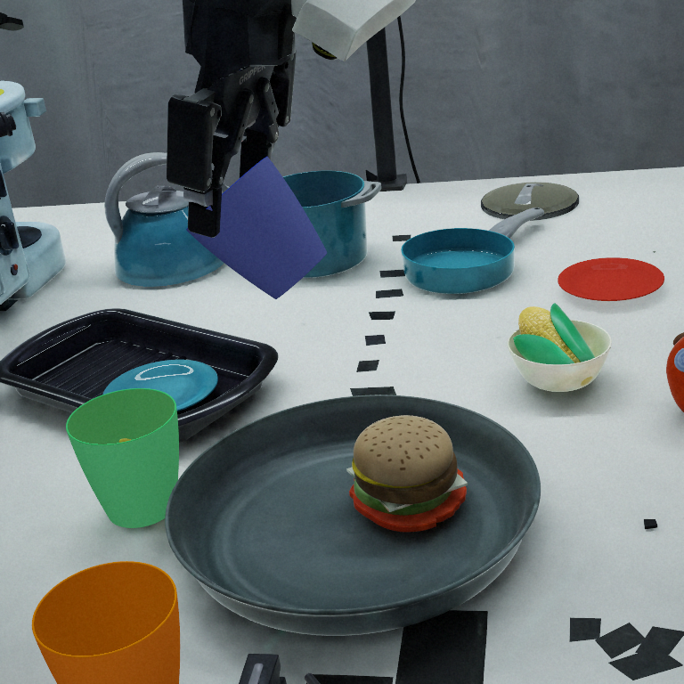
What distance is there between the green cup at (146,484) and the kettle lid at (164,202)? Answer in mm. Reply in plain English. 492 millimetres
closer to camera: the small teal frying pan at (431,268) or the green cup at (146,484)? Reply in plain English. Pretty sure it's the green cup.
Camera-to-blue cup at (278,228) range? Answer in mm. Reply in plain English. I'd say 769 millimetres.
